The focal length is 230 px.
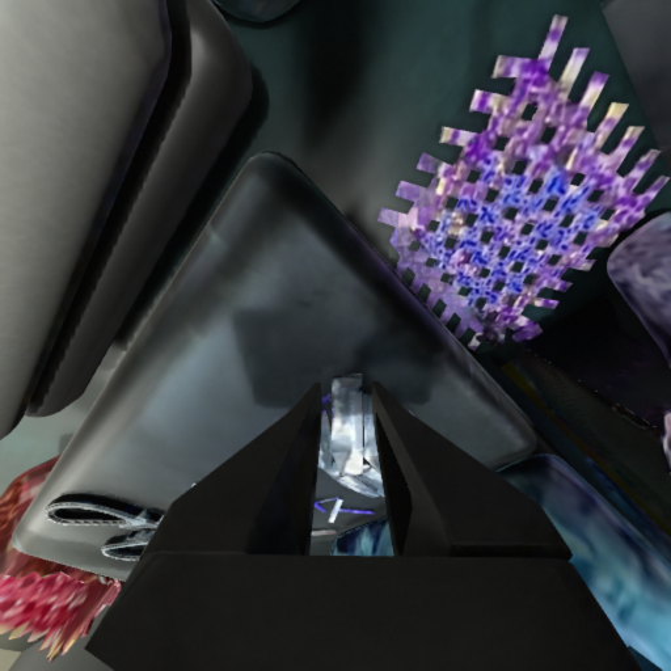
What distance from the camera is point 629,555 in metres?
0.114

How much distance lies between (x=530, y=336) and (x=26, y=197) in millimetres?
511

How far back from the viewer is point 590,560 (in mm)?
117

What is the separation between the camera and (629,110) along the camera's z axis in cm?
22.8

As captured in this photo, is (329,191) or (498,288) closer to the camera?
(329,191)

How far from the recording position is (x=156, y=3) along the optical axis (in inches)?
4.15

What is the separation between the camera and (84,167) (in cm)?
12.3

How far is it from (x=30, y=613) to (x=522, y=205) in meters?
1.040

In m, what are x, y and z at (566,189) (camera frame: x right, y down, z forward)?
(0.259, -0.164, 0.255)

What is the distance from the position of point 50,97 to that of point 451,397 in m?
0.241

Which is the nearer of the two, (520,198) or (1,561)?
(520,198)

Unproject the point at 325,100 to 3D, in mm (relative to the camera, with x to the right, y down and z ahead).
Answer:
(-10, -237, 230)

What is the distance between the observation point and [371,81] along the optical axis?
22.3 cm

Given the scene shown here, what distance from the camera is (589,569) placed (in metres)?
0.115

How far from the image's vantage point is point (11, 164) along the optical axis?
0.347 feet

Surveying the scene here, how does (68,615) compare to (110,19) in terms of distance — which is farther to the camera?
(68,615)

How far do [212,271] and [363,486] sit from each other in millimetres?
180

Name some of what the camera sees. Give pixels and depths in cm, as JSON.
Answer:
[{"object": "purple woven mat", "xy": [530, 76], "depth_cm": 21.4}, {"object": "scissors", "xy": [60, 513], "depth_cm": 20.7}, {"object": "silver strip", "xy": [344, 437], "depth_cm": 14.8}]
